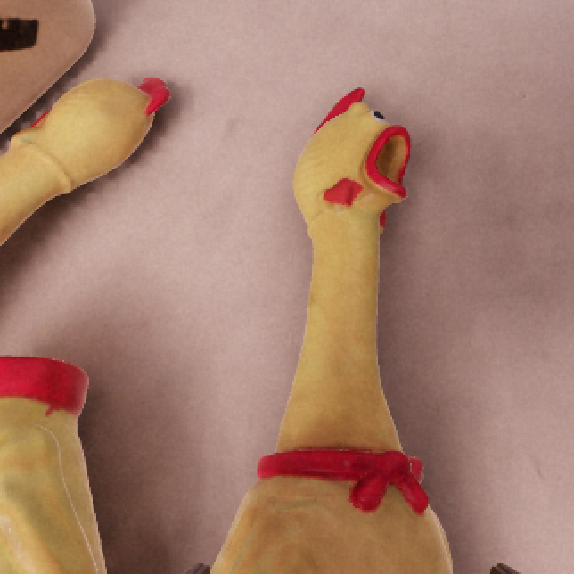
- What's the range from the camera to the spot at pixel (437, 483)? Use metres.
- ~0.187 m
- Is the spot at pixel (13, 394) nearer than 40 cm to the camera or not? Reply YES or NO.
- YES
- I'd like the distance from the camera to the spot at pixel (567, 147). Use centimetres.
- ~22.0 cm
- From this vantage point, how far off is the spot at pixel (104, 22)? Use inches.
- ~10.5 in
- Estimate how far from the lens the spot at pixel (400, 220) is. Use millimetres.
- ~217 mm
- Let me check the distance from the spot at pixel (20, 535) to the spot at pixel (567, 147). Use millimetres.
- ~257 mm
